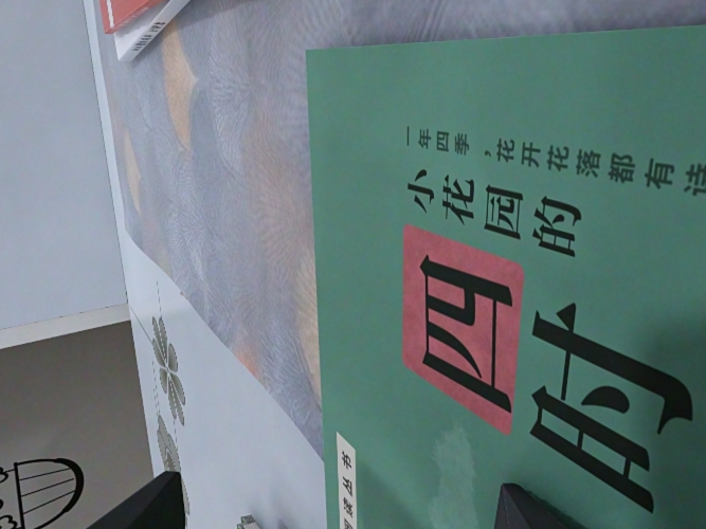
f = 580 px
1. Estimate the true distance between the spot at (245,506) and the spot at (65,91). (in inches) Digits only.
13.5
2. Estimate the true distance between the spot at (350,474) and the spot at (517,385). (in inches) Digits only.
3.2
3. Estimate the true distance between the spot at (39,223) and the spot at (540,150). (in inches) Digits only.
19.0
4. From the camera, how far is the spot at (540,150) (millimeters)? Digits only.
87
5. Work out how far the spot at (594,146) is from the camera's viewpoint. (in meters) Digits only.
0.079
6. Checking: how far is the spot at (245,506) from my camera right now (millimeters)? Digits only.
317
